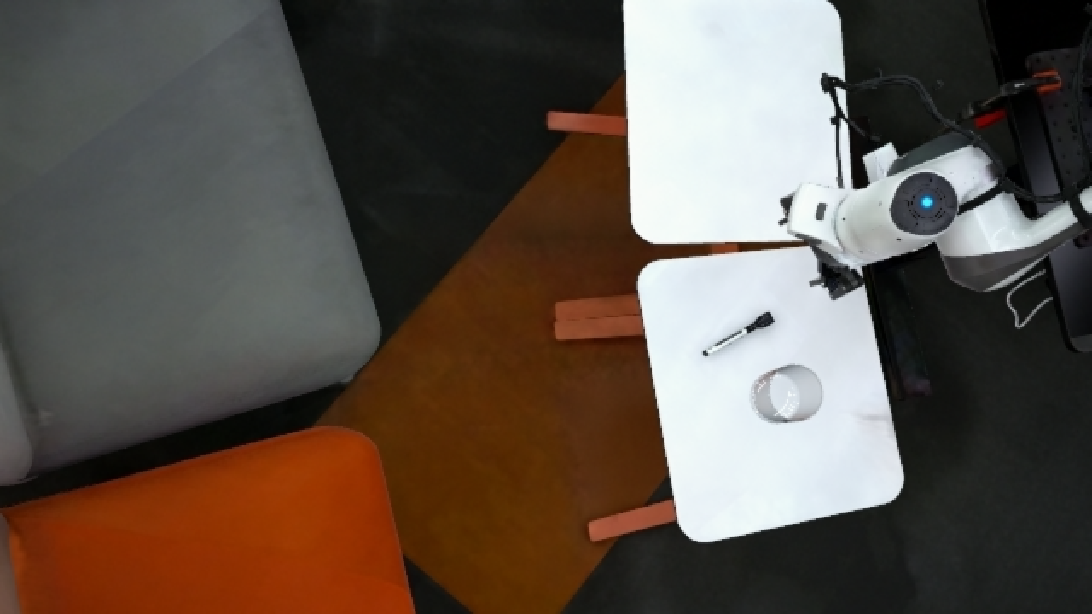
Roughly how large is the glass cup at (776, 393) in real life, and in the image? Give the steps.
Physical size ≈ 10.2 cm
Opposite edges: (750, 393), (821, 393)
Size in the image = 821 - 750 = 71 px
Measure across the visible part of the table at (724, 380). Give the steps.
Physical size ≈ 41.7 cm
Opposite edges: (703, 255), (750, 533)
Size in the image = sqrt((750 - 703)^2 + (533 - 255)^2) = 282 px
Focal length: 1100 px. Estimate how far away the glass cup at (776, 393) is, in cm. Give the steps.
Distance from the camera = focal length * physical size / size in the image = 1100 * 10.2 / 71 = 158.0 cm
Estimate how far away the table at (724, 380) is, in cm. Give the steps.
Distance from the camera = focal length * physical size / size in the image = 1100 * 41.7 / 282 = 162.7 cm
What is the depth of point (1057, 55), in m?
1.665
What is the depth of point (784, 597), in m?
2.230
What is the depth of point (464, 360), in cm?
220.8
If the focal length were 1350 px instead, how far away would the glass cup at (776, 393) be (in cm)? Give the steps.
Distance from the camera = focal length * physical size / size in the image = 1350 * 10.2 / 71 = 193.9 cm
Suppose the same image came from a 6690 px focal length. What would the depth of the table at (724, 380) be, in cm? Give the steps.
Distance from the camera = focal length * physical size / size in the image = 6690 * 41.7 / 282 = 989.3 cm
